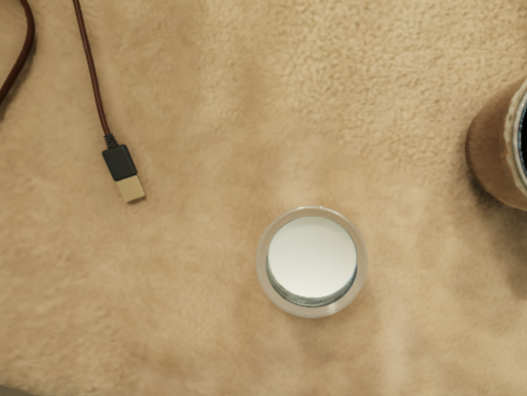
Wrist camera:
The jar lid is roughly 4.2 cm across.
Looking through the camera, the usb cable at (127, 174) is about 28.1 cm away.
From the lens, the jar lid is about 23.7 cm away.
